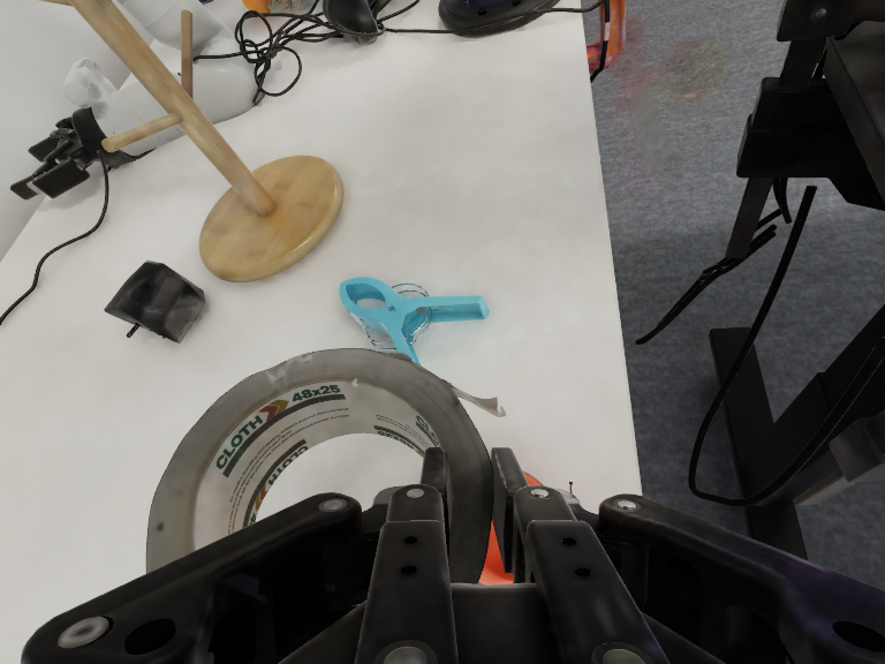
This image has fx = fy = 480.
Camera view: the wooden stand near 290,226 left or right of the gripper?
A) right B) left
B) left
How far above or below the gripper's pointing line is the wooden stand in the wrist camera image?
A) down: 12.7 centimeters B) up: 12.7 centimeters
B) up: 12.7 centimeters
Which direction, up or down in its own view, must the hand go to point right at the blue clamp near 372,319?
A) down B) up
B) up
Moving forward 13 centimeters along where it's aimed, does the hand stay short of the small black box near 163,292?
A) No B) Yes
B) Yes
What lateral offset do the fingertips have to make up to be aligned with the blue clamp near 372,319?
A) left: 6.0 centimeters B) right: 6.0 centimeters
A) left: 6.0 centimeters
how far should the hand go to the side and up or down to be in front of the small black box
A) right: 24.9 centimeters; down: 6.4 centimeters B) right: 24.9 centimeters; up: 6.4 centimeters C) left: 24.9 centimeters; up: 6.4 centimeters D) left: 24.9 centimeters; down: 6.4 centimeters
C) left: 24.9 centimeters; up: 6.4 centimeters
